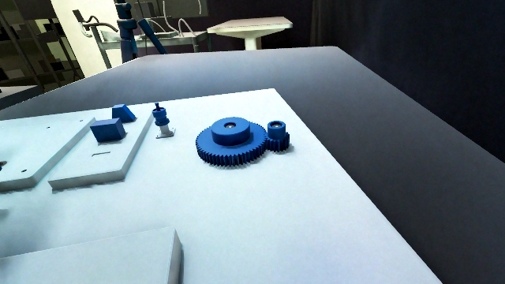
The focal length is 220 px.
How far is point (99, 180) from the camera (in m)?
0.16
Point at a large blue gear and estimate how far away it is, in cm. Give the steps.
Position in the image: (236, 143)
Edges: (195, 142), (266, 142)
Size in the image = 266 - 195 = 71 px
Actual size ~ 6.0 cm
Depth = focal length * actual size / size in the image = 220 * 6.0 / 71 = 18.6 cm
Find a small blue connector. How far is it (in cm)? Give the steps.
Position in the image: (156, 112)
Edges: (155, 102), (163, 125)
Size in the image = sqrt((163 - 155)**2 + (125 - 102)**2) = 24 px
Actual size ~ 2.2 cm
Depth = focal length * actual size / size in the image = 220 * 2.2 / 24 = 20.2 cm
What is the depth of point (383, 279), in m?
0.10
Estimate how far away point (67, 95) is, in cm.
38.3
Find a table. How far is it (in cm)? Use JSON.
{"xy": [233, 29], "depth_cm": 153.3}
